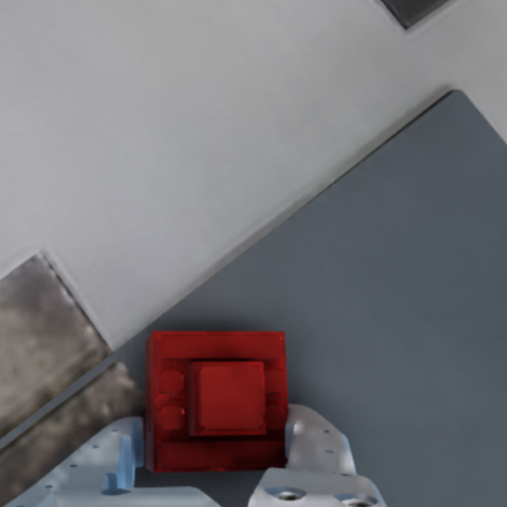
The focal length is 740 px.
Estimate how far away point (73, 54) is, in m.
0.212
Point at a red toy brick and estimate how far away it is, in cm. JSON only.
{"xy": [217, 409], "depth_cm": 15.9}
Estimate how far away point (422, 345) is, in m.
0.205
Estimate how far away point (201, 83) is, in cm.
21.6
